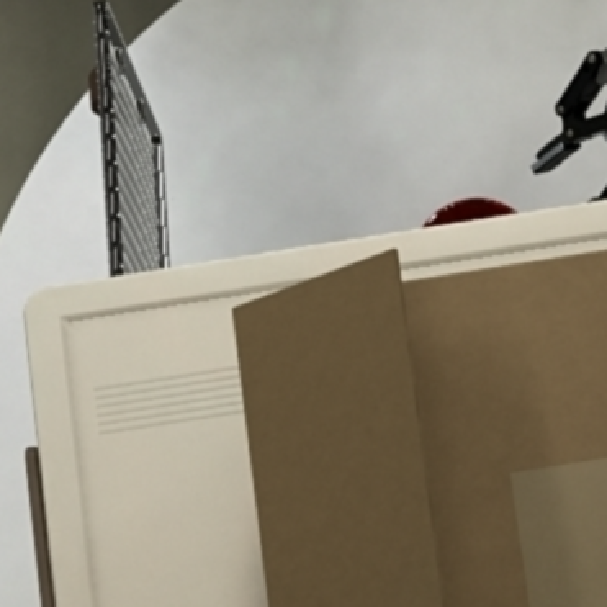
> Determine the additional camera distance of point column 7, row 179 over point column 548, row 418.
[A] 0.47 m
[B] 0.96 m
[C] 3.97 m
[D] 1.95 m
D
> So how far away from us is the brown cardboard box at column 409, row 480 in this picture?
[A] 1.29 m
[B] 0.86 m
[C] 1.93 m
C
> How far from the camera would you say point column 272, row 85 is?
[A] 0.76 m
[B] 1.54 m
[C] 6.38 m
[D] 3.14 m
D
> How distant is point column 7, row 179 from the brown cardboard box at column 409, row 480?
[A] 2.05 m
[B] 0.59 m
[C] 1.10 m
A
